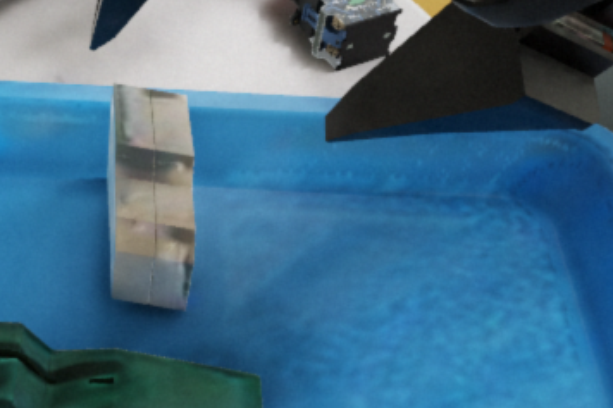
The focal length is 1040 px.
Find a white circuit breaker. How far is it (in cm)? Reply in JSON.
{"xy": [148, 126], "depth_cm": 37.4}
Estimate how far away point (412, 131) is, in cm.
30.9
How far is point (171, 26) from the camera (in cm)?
51.6
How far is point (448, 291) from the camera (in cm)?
40.0
